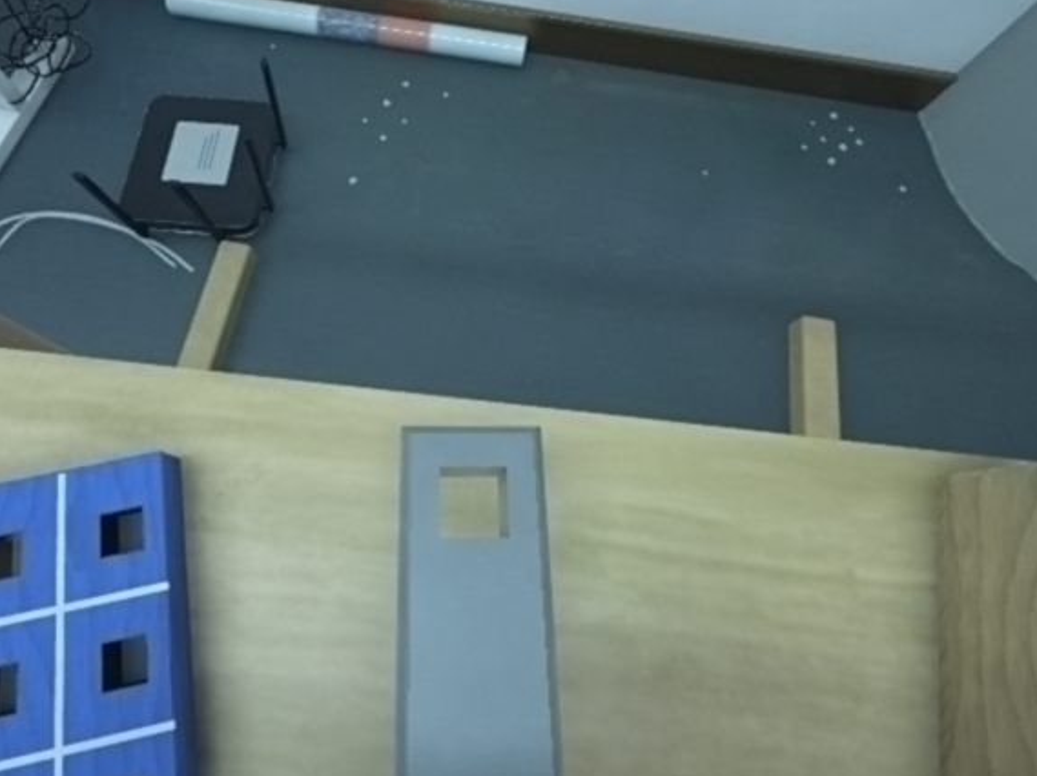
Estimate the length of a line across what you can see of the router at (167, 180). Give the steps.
Actual size ≈ 28.0 cm
Edge pixels: (103, 204), (285, 139)
Size in pixels = √((285 - 103)² + (204 - 139)²) = 193 px
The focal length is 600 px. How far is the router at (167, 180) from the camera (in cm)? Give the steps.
Distance = focal length · actual size / size in pixels = 600 · 28.0 / 193 = 87.0 cm
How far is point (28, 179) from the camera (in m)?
0.93
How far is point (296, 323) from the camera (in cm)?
84.8
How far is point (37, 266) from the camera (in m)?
0.88
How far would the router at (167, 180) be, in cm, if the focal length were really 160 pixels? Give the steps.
Distance = focal length · actual size / size in pixels = 160 · 28.0 / 193 = 23.2 cm
